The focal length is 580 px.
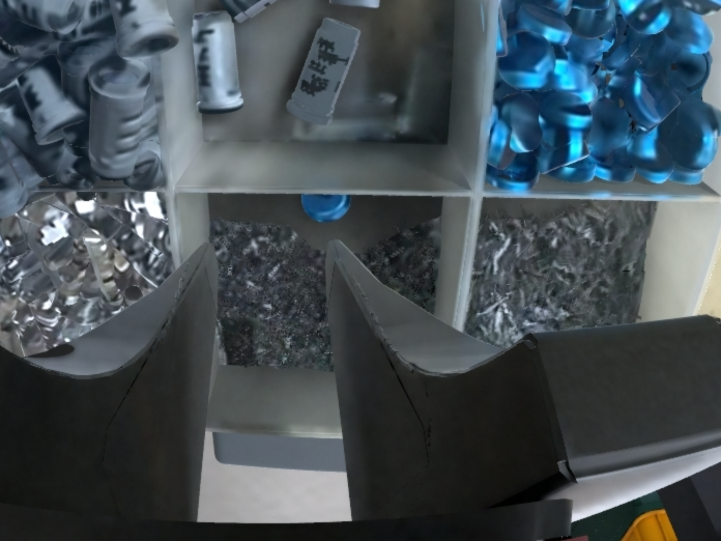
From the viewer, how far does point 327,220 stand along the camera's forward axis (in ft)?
0.633

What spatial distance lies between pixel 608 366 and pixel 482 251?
0.164m

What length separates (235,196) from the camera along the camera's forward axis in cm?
19.3

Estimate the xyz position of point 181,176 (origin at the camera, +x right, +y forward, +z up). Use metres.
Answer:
(-0.050, 0.156, 0.026)

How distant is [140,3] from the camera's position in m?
0.109

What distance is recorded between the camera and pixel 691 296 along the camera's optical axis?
17.7 cm

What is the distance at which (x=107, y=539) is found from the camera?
0.092 feet

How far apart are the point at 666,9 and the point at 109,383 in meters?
0.171

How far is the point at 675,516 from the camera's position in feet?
1.499

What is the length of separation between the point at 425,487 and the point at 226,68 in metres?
0.135

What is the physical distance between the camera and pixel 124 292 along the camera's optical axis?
18.2cm

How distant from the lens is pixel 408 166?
168 mm

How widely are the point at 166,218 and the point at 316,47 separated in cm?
6.8

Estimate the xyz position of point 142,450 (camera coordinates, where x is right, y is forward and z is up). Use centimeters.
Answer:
(-3.0, 7.5, -2.6)

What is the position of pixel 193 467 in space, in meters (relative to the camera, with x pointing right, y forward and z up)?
(-0.034, 0.114, -0.042)

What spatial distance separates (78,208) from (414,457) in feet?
0.457

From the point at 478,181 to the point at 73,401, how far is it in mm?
122

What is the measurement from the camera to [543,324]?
0.216 m
